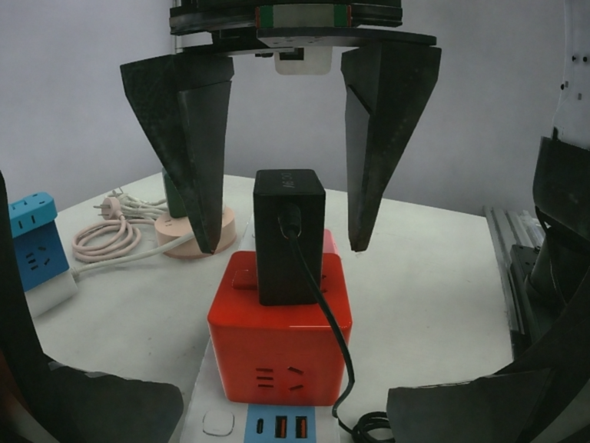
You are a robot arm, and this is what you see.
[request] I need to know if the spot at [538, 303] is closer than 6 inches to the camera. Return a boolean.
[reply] False
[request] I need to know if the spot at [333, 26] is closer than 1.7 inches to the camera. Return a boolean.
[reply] False
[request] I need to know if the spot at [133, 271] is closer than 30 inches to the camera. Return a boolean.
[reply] True
